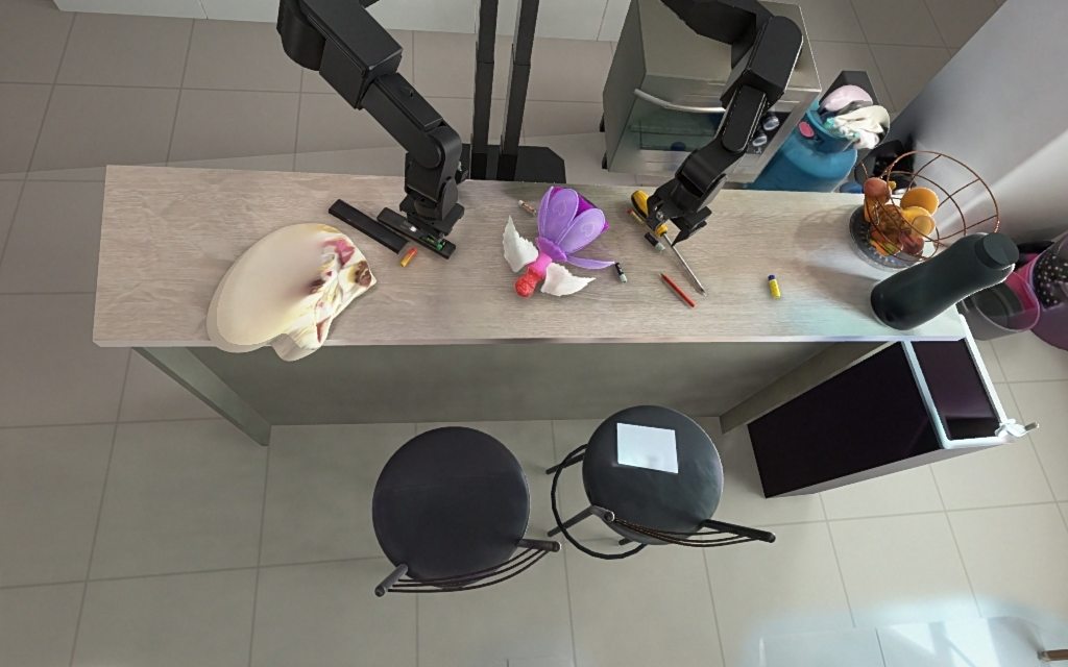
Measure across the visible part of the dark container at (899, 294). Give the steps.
Physical span: about 9.7 cm
Edges: (932, 256), (957, 302)
Span in pixels = sqrt((957 - 932)^2 + (302 - 256)^2) = 52 px
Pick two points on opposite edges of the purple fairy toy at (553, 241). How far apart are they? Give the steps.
Physical span: about 20.5 cm
Edges: (506, 258), (607, 224)
Span in pixels = sqrt((607 - 506)^2 + (258 - 224)^2) = 107 px
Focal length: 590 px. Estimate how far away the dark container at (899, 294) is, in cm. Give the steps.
Depth = focal length * physical span / span in pixels = 590 * 9.7 / 52 = 110.1 cm
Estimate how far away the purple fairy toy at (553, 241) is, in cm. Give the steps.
Depth = focal length * physical span / span in pixels = 590 * 20.5 / 107 = 113.0 cm
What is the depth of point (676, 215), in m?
1.10
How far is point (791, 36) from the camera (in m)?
1.10
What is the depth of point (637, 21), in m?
2.04
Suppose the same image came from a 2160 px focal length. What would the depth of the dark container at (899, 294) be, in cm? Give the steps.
Depth = focal length * physical span / span in pixels = 2160 * 9.7 / 52 = 402.9 cm
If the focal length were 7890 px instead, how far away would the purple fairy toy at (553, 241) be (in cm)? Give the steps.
Depth = focal length * physical span / span in pixels = 7890 * 20.5 / 107 = 1511.6 cm
